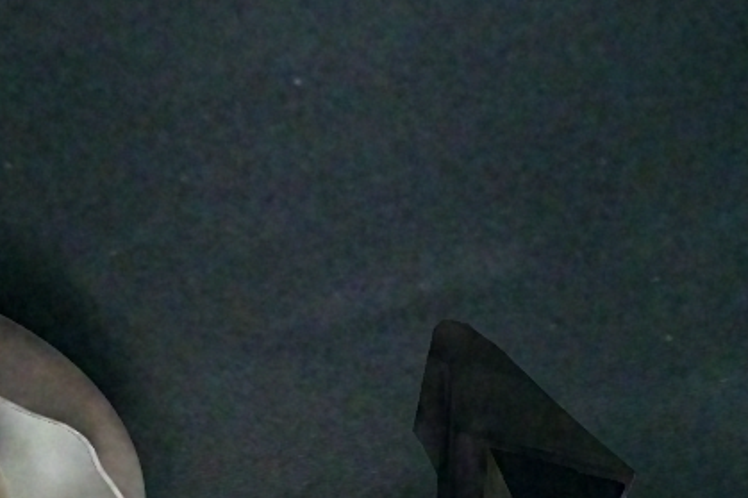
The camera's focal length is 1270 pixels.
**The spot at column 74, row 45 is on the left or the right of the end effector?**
Left, that's it.

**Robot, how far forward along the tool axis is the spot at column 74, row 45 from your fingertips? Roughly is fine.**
It's 7 cm.

